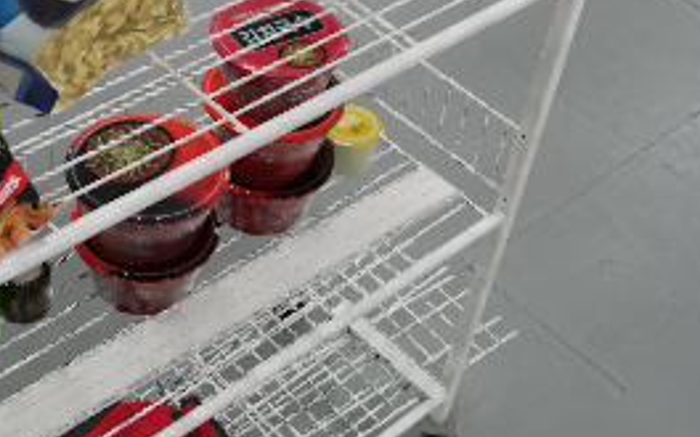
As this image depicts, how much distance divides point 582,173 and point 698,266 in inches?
8.30

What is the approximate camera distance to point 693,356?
1.571 meters

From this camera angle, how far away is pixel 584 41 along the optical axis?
2.031 metres

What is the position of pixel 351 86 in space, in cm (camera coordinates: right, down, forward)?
(0.0, -8.8, 81.0)

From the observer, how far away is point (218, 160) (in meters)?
0.742

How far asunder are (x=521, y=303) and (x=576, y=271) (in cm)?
10.5

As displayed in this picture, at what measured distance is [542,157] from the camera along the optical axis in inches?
70.99

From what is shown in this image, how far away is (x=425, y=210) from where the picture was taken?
112.2cm

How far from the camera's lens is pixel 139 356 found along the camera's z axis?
0.954 meters

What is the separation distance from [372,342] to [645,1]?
3.507 feet

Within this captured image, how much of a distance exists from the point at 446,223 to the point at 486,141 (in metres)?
0.194

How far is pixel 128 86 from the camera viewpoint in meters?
1.781

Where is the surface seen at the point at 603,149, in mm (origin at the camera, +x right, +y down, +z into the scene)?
(370, -102, 1837)

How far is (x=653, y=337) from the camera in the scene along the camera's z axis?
5.194ft
